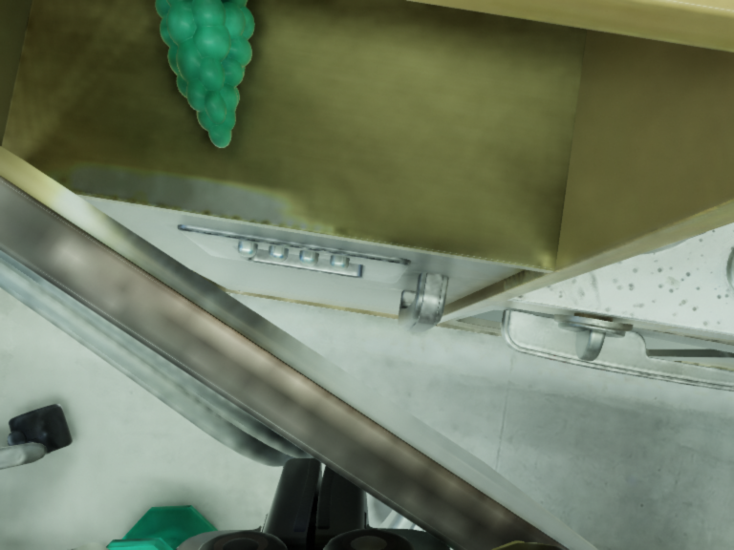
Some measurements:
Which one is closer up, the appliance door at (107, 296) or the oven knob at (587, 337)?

The appliance door is in front.

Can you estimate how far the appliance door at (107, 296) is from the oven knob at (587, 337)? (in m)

~0.511 m

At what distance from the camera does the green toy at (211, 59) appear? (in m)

The green toy at (211, 59) sits about 0.334 m away.

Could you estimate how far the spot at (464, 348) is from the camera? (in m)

It's about 1.108 m away.

